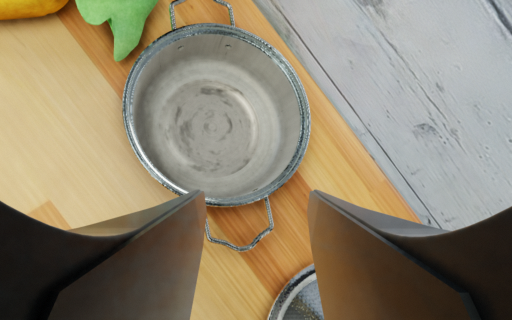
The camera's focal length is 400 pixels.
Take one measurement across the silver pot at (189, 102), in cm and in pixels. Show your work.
Real size ≈ 9.9 cm
Edges: (152, 42), (280, 187)
Size in pixels = √((280 − 152)² + (187 − 42)²) = 193 px
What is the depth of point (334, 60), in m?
0.238
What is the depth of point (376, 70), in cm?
21.9
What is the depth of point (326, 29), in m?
0.229
